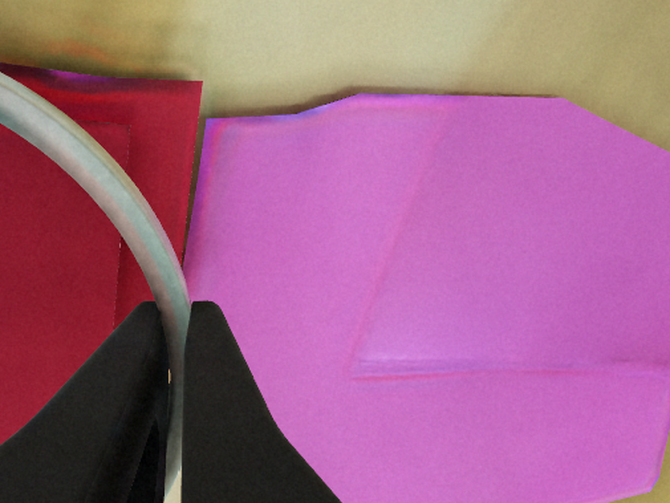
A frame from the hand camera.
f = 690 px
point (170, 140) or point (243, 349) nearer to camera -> point (170, 140)
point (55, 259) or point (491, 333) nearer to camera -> point (55, 259)
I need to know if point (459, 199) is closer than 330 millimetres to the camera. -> yes
